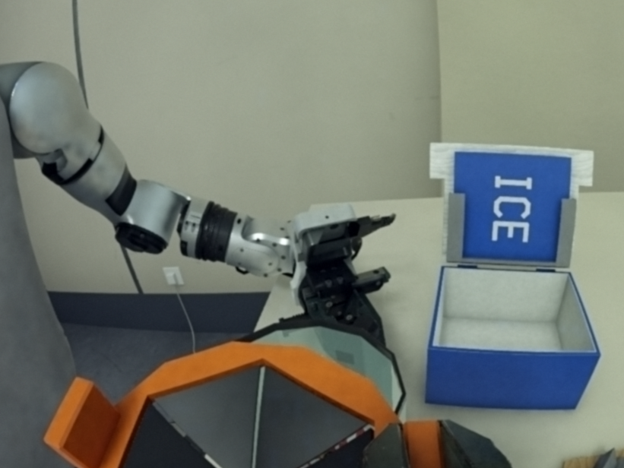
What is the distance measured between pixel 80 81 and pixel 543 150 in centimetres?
159.1

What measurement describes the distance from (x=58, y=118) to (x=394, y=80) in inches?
41.09

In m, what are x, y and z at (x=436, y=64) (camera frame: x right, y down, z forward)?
(0.386, -0.551, 1.015)

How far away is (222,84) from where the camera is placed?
1140 mm

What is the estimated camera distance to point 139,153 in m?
1.293

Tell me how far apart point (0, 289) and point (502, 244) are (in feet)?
1.287

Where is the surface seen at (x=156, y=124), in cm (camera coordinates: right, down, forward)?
(-60.2, -40.1, 123.3)

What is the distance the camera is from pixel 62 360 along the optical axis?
0.212 meters

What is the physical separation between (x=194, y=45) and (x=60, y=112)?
1.061 metres

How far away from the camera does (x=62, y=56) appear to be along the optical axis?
1.145 metres

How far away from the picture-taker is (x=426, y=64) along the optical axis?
1.020 m

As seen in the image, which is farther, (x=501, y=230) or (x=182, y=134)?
(x=182, y=134)

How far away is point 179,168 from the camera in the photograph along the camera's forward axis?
1297 mm

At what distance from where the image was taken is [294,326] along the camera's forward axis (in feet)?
0.683

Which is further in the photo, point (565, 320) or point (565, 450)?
point (565, 320)

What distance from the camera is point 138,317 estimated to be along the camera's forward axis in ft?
5.496

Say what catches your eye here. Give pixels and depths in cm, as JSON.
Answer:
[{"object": "cool box", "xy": [472, 337], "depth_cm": 31.6}, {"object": "flat blue ice panel", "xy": [508, 225], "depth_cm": 29.2}]

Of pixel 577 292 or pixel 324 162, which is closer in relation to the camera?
pixel 577 292
